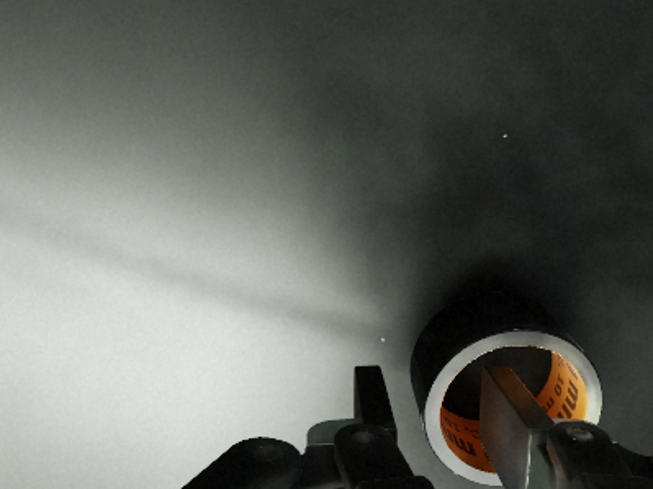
the depth at the small tape roll @ (575, 375) (centimeters)? Leave out the unit.
16.4
How far is the small tape roll @ (575, 375) located from point (621, 30) (centimeters)? Leave out the unit.
8.8
What depth would a depth sensor at the camera report for point (408, 35) (centimeters)? Leave out the unit.
15.9
